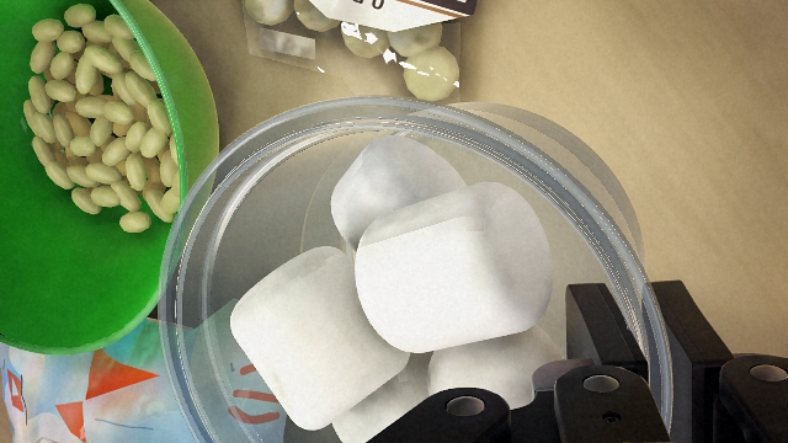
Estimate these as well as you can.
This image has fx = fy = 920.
Query: left or right to line up w/ the peanuts at (131, 85)?
Result: Left.
Query: In the image seen by the wrist camera, must the arm shift upward or downward to aim at the peanuts at (131, 85)?
Result: Up.
Query: Teleop check — nudging the hand 30 centimeters forward, would it still be short of the peanuts at (131, 85)? (yes/no)
Result: No.
